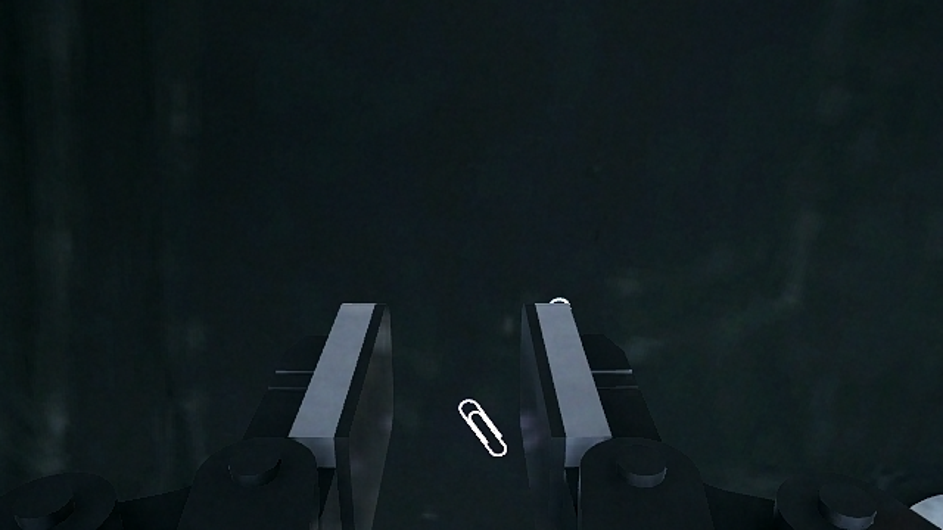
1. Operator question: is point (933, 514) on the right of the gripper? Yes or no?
Yes.
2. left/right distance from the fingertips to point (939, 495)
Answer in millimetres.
Right: 182 mm.
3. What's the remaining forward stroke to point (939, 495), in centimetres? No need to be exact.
~14 cm.
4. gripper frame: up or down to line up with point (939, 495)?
Down.
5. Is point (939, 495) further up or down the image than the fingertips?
Down.
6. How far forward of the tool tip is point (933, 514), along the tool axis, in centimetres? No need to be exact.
~13 cm.
